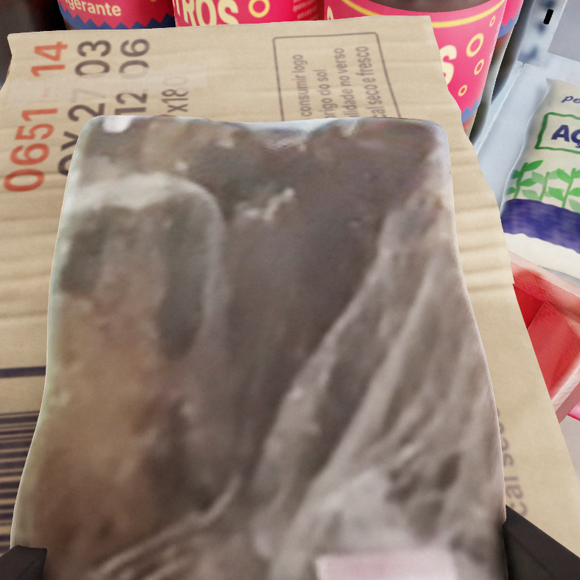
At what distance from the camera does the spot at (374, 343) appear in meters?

The spot at (374, 343) sits about 0.121 m away.

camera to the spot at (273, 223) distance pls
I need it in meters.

Close to 0.138 m.

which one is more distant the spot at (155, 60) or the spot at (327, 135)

The more distant is the spot at (155, 60).

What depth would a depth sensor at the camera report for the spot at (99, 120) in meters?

Roughly 0.156 m.

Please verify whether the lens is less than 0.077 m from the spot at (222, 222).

no

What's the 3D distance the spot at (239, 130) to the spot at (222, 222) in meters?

Around 0.029 m, point to point.

